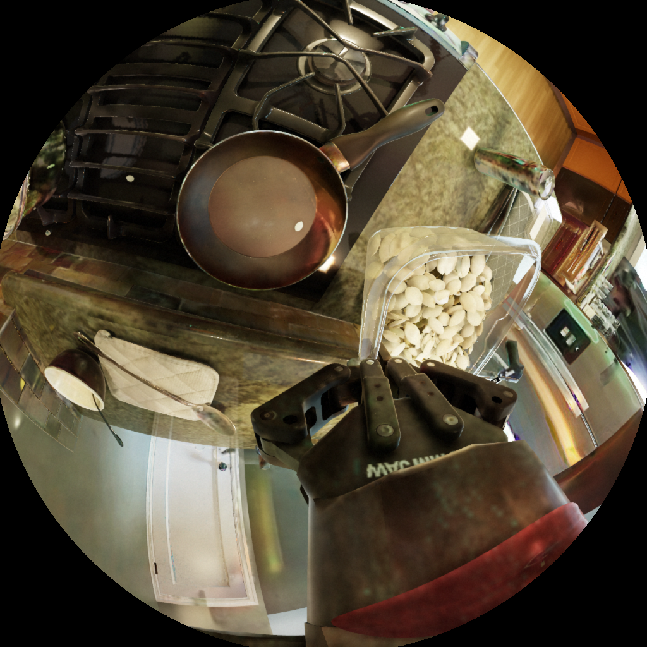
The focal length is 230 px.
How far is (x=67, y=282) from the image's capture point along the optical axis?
0.651 ft

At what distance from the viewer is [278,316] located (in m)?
0.42

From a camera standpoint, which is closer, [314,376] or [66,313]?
[314,376]

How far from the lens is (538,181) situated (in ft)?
0.56

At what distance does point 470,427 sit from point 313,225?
0.929 feet

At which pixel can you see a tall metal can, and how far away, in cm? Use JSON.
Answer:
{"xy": [496, 160], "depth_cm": 23.0}

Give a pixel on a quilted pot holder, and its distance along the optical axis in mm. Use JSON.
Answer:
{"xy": [175, 380], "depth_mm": 280}

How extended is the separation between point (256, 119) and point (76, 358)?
37.9 centimetres

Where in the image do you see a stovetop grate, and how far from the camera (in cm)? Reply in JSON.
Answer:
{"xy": [150, 235], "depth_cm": 26.4}

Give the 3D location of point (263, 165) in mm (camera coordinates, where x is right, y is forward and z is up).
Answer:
(-71, 217, 185)

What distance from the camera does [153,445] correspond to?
1193 millimetres

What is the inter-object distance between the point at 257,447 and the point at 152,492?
54.53 inches

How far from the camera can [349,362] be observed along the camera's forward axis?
136 mm

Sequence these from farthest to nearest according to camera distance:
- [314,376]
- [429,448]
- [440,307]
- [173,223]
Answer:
[173,223] → [440,307] → [314,376] → [429,448]

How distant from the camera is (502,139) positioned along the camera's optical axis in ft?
0.80

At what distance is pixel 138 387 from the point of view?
0.915 ft

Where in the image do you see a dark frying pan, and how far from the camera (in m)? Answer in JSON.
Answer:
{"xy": [264, 247], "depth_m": 0.294}

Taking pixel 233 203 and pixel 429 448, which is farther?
pixel 233 203

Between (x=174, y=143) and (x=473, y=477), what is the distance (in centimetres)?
40.7

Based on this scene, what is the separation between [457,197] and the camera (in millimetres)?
339

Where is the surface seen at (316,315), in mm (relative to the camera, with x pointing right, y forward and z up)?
(-14, 482, 17)
